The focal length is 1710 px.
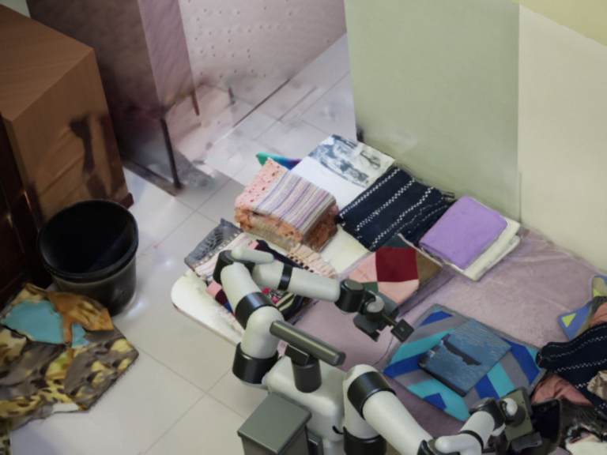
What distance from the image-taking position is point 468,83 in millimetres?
4378

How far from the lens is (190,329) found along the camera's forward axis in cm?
538.7

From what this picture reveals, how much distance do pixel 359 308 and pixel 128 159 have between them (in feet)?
6.815

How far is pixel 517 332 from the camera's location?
435.1cm

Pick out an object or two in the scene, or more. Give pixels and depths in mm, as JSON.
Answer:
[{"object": "black bucket", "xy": [106, 270], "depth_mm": 5202}, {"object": "folded purple cloth", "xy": [465, 231], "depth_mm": 4493}]

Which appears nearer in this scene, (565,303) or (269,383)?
(269,383)

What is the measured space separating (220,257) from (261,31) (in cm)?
202.7

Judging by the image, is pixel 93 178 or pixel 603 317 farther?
pixel 93 178

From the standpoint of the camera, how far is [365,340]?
4371 millimetres

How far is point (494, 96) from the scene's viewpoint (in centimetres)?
434.7

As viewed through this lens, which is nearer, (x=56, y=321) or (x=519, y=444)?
(x=519, y=444)

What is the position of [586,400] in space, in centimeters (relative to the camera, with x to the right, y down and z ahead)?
(67.5, 41.2, 406.6)

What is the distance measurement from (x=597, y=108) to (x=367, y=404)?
105.0 cm

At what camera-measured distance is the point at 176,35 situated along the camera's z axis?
5.416 metres

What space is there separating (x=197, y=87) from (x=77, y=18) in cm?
46.2

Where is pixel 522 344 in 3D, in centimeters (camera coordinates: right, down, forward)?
(55.2, 29.6, 430.7)

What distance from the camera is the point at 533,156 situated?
4.402 meters

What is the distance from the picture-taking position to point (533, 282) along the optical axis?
4.450 m
